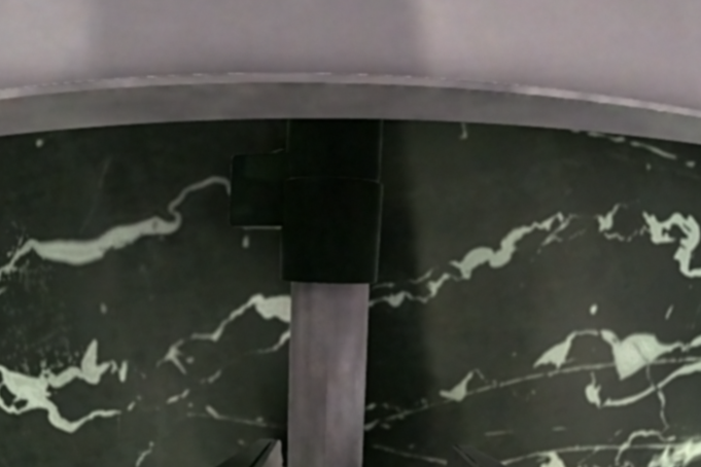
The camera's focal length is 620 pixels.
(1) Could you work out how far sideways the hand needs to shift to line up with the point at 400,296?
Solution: right by 0.5 inches
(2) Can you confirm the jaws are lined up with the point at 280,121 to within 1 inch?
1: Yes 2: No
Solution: 2
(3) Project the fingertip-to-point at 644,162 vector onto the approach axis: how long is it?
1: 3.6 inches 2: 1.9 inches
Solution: 1
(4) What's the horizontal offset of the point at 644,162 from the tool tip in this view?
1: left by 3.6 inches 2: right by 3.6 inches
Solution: 2
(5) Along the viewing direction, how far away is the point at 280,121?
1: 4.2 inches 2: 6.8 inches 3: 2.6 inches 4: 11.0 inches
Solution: 2
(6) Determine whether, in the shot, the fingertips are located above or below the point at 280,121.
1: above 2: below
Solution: 2
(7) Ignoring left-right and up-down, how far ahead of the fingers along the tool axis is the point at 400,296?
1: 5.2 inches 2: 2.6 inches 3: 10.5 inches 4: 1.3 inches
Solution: 2
